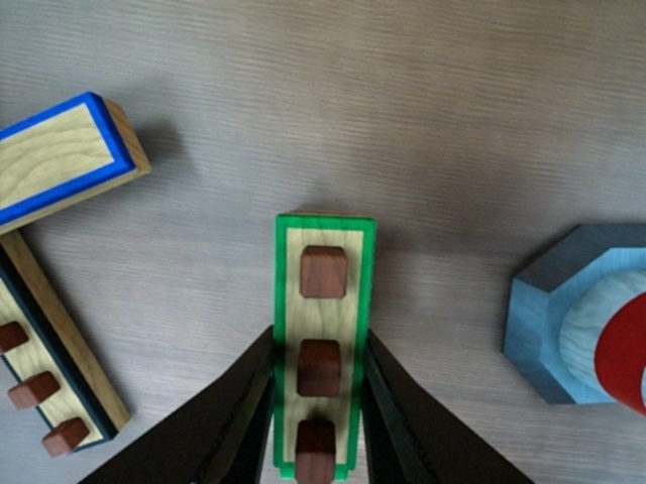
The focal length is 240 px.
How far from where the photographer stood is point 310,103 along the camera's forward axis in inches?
4.90

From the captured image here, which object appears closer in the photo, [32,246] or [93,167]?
[93,167]

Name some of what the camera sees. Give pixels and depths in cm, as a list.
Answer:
- black-trimmed wooden block [90, 403]: 14.0 cm
- blue-trimmed wooden beam [71, 140]: 9.8 cm
- green-trimmed wooden block [312, 246]: 7.3 cm

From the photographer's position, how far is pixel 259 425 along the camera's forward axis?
7.4cm

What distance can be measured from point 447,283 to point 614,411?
0.470 ft

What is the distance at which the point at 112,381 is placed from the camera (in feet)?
0.51

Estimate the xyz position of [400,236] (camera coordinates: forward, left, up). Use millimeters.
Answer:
(137, -43, 3)

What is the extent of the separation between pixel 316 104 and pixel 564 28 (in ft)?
0.41

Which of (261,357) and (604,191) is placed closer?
(261,357)

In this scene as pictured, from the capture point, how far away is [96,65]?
12.2cm

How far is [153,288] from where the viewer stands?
143 mm

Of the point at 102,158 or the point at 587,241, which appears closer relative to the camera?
the point at 102,158

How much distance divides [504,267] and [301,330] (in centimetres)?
12.6

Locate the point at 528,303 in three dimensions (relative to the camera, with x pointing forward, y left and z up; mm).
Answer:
(132, -112, -33)

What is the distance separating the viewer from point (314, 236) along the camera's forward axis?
2.96 inches

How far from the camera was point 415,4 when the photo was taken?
0.12 meters

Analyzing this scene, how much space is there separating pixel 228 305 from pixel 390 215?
108 mm

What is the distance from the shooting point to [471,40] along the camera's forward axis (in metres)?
0.12
